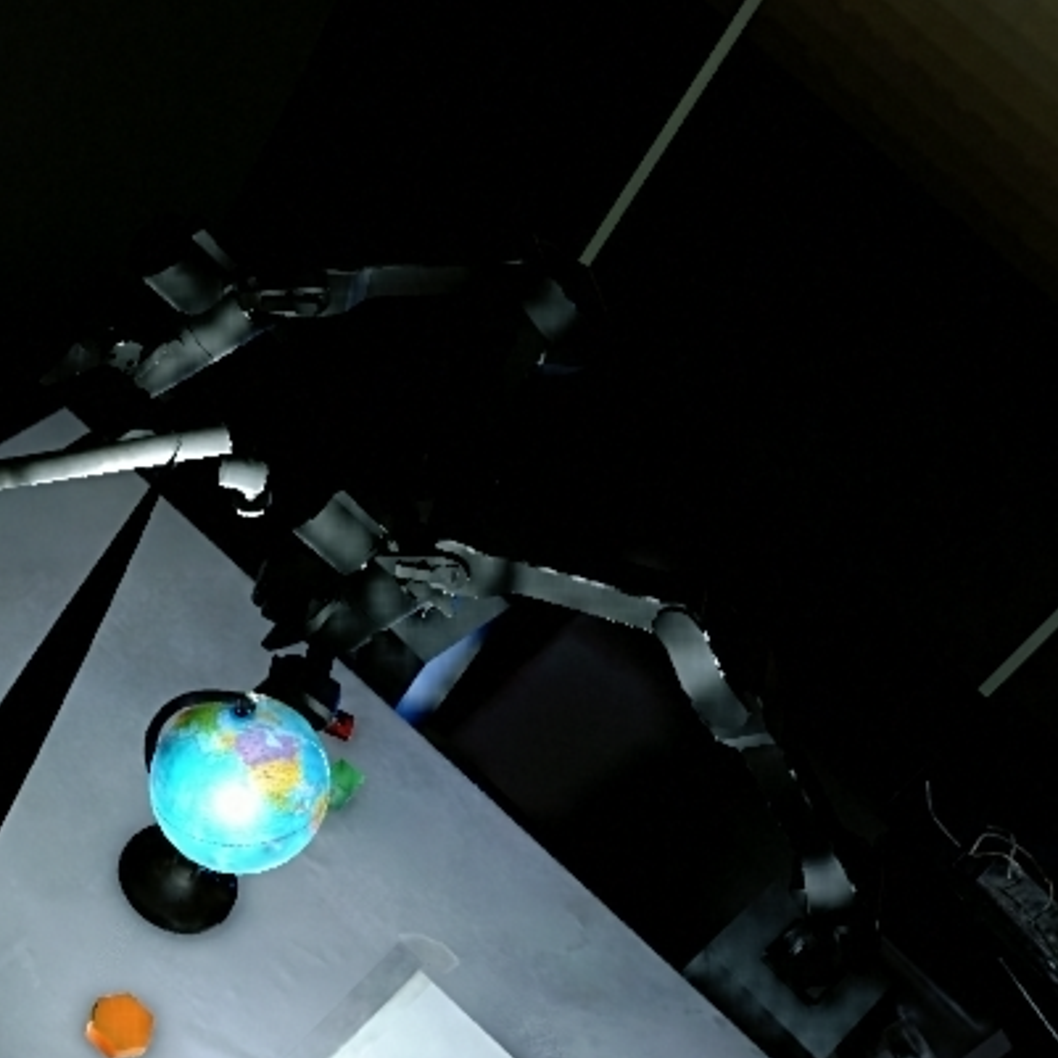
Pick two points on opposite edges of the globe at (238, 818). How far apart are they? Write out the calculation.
Real size: about 12.6 cm
Edge pixels: (150, 799), (313, 834)
Size in pixels = sqrt((313 - 150)^2 + (834 - 799)^2) = 167 px
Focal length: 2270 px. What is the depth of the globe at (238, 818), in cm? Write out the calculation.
Distance from the camera = focal length * real size / size in pixels = 2270 * 12.6 / 167 = 171.3 cm
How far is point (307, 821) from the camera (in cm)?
171.5
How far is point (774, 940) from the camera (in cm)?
206.5
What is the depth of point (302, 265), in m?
1.777
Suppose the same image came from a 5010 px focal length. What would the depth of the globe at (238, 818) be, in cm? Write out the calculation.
Distance from the camera = focal length * real size / size in pixels = 5010 * 12.6 / 167 = 378.0 cm
